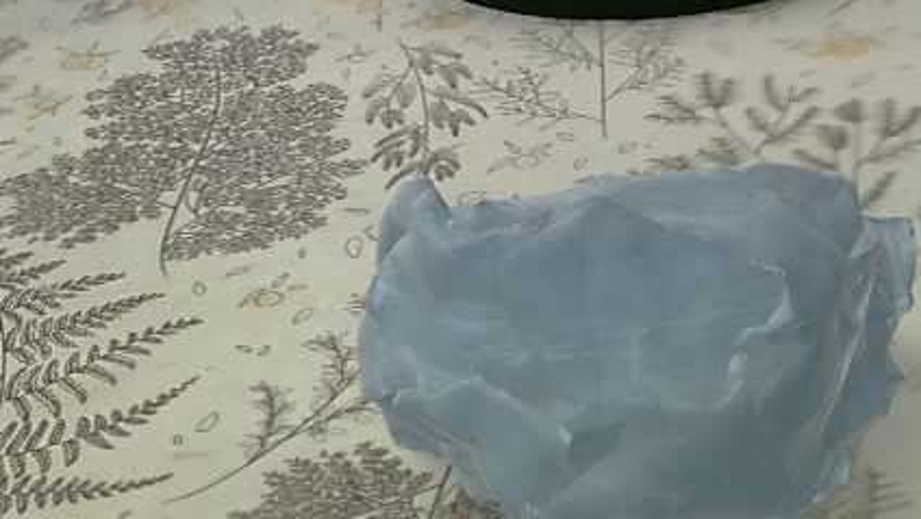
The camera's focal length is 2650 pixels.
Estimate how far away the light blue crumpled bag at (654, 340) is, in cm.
59.6
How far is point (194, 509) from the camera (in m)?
0.613
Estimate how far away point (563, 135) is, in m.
0.767
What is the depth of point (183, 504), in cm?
61.5
